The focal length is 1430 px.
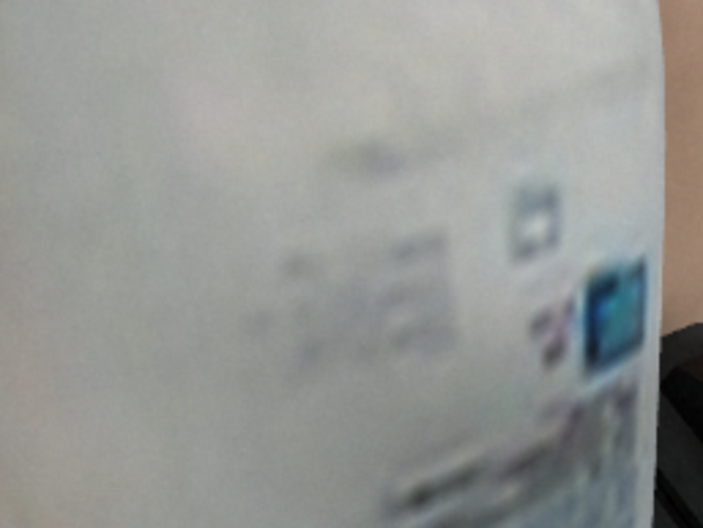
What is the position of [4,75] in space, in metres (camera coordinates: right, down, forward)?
(-0.028, -0.015, 0.115)

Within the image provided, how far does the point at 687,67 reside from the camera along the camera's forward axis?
207 millimetres

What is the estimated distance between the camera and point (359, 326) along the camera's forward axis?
12.9 cm

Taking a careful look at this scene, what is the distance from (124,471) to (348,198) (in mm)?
31

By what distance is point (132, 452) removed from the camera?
0.401 ft

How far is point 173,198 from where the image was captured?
0.119 meters

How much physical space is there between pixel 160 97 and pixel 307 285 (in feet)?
0.069

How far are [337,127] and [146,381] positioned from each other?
28 millimetres

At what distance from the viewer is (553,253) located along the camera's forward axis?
0.476ft

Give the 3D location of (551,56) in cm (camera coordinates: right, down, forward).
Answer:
(2.0, -2.0, 14.2)

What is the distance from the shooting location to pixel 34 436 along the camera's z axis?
122mm

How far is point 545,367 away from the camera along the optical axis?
0.480 ft

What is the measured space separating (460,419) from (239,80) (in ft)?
0.133

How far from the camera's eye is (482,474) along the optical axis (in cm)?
14.1

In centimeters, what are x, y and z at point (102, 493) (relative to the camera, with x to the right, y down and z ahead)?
(-2.2, 2.0, 12.3)

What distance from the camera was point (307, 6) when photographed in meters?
0.124
